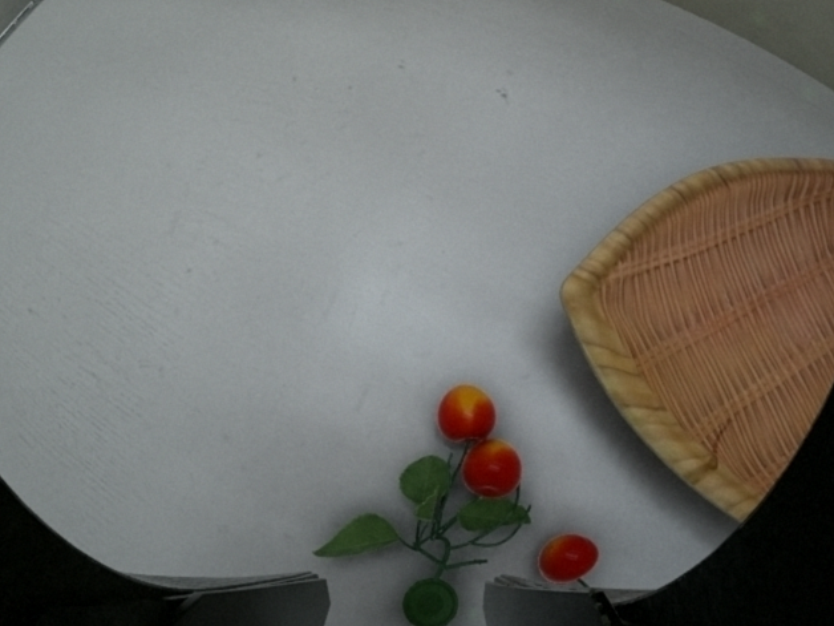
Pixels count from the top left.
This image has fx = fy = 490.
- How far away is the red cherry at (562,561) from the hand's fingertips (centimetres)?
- 9.4 cm
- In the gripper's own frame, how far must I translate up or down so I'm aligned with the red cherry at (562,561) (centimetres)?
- 5.3 cm down
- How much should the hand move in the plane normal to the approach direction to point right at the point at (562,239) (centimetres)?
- 7.1 cm to the right, 5.7 cm up
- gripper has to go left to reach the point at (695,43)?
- nope
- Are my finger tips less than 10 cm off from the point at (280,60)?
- nope
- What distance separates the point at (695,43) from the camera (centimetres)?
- 28.5 cm
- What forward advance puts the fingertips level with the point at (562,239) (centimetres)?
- 14.7 cm
